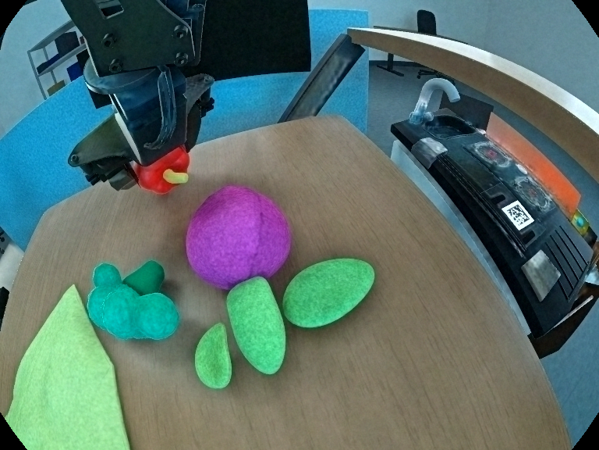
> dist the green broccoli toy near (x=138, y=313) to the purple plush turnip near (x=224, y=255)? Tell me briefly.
5.1 centimeters or so.
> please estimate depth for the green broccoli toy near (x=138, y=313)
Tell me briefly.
8.9 centimeters, roughly.
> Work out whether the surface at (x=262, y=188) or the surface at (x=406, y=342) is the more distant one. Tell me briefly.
The surface at (x=262, y=188), by depth.
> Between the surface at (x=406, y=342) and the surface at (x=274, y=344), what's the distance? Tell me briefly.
Best guess: 6.5 centimeters.
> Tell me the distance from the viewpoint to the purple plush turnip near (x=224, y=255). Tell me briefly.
9.9 centimeters or so.
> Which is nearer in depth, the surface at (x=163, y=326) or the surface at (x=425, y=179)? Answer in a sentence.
I'd say the surface at (x=163, y=326).
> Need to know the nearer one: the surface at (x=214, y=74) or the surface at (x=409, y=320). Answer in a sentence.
The surface at (x=409, y=320) is closer to the camera.
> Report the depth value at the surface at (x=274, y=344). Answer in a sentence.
I'd estimate 8.3 centimeters.
